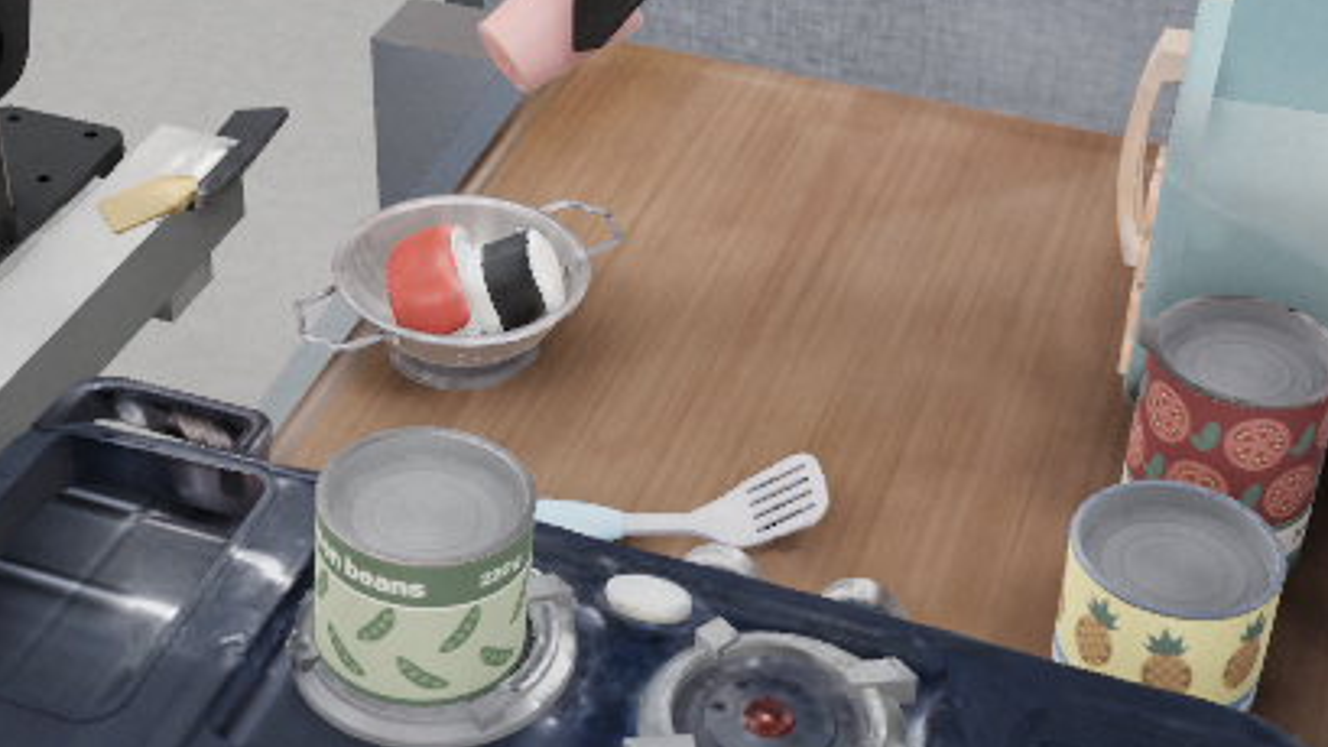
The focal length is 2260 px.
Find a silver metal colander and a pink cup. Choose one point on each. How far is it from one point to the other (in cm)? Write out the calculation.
Silver metal colander: pixel (349, 277), depth ≈ 86.7 cm
Pink cup: pixel (524, 40), depth ≈ 85.9 cm
Difference across the image ≈ 11.2 cm
Depth difference = 86.7 - 85.9 = 0.8 cm
Total distance = sqrt(difference across the image^2 + depth difference^2) = sqrt(11.2^2 + 0.8^2) = 11.2 cm
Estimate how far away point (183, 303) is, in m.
1.04
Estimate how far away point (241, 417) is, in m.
0.78
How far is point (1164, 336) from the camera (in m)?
0.76
